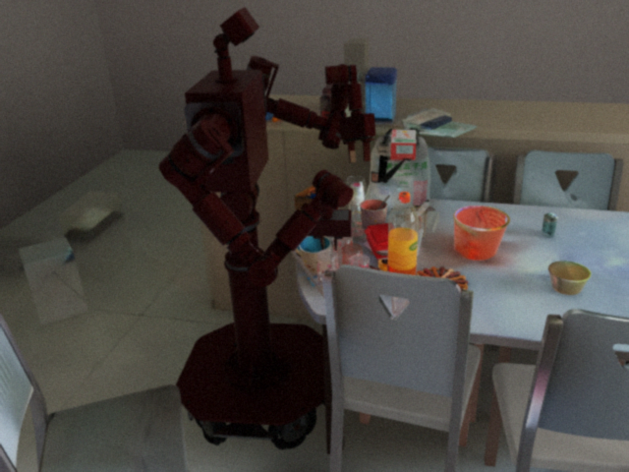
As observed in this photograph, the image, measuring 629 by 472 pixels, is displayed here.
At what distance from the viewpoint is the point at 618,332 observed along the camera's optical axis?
129.2cm

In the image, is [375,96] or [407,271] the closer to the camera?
[407,271]

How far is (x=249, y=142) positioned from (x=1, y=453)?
3.326 ft

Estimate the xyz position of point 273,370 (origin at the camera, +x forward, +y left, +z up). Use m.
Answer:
(2.233, 0.153, -0.505)

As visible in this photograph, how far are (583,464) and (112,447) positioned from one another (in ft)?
4.246

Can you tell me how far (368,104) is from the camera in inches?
93.55

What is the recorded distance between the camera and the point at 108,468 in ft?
5.311

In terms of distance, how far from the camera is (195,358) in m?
2.328

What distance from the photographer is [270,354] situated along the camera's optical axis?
2214mm

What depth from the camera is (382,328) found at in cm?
157.5

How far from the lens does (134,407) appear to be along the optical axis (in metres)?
1.824

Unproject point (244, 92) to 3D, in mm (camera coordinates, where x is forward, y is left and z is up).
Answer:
(1659, 196, 400)

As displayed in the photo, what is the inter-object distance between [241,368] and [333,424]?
1.779 ft

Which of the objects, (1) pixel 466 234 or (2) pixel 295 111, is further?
(2) pixel 295 111

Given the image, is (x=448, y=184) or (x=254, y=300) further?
(x=448, y=184)

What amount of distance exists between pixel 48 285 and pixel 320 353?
1.458m

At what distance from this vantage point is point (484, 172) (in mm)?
2265

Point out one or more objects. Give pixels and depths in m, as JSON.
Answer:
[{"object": "chair", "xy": [431, 364], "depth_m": 1.589}, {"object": "blue bin", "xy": [379, 78], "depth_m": 2.315}, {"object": "orange juice bottle", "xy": [407, 244], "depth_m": 1.706}]
